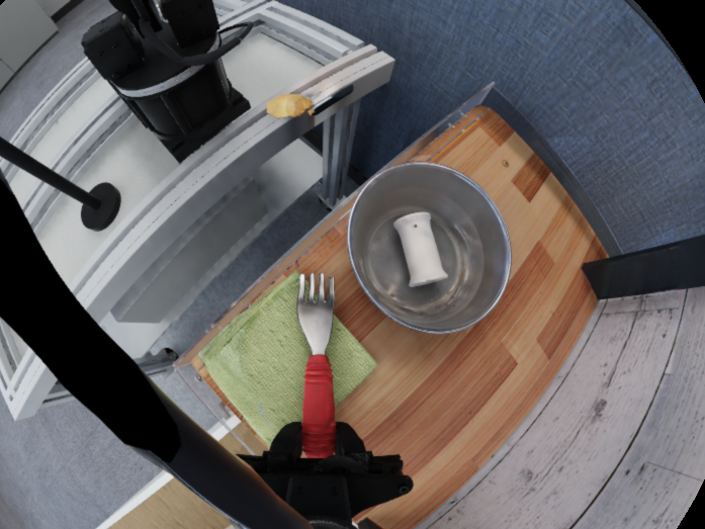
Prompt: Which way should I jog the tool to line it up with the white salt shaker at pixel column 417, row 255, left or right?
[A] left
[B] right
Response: B

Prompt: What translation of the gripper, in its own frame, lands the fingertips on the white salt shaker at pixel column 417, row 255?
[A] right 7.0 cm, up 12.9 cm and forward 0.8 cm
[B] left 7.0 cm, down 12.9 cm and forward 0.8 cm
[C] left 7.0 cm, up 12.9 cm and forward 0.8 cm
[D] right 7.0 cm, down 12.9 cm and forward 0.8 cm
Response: A

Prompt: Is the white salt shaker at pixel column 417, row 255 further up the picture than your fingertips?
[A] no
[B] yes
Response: B

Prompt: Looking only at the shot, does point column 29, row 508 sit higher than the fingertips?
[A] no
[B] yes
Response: A

